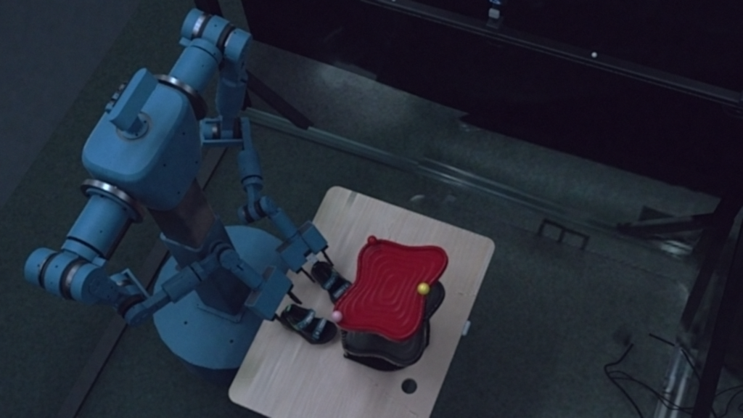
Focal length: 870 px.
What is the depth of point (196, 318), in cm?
313.5
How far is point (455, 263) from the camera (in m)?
2.817
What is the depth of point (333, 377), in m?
2.667
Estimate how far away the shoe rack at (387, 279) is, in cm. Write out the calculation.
True span ~ 26.1 cm
Opposite edges: (347, 288), (431, 316)
Apparent span = sqrt((431 - 347)**2 + (316 - 288)**2) = 89 px
Depth = focal length * true span / apparent span = 870 * 26.1 / 89 = 255.1 cm
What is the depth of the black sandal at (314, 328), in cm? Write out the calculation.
True span ~ 17.5 cm
Opposite edges: (283, 309), (332, 339)
Apparent span = sqrt((332 - 283)**2 + (339 - 309)**2) = 57 px
Depth = focal length * true span / apparent span = 870 * 17.5 / 57 = 267.1 cm
